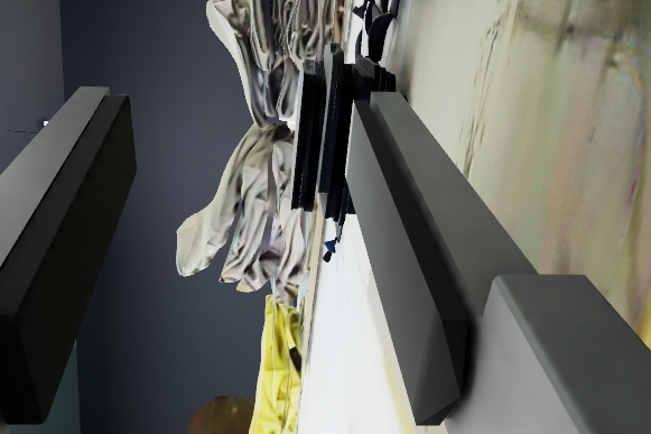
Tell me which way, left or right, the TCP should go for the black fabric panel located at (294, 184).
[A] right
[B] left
A

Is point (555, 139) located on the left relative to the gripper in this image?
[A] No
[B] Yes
A

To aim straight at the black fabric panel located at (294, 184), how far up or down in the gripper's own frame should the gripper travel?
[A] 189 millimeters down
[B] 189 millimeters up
A

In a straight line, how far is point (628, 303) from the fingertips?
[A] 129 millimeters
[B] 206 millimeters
A

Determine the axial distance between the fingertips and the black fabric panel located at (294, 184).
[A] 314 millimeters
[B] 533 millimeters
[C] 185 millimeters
A

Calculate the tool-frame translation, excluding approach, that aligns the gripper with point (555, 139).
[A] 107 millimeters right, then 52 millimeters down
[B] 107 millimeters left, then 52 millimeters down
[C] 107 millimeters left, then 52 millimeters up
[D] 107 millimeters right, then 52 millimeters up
A

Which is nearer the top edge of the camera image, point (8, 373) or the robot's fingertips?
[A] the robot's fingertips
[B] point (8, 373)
A

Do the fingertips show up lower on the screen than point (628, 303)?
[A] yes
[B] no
B

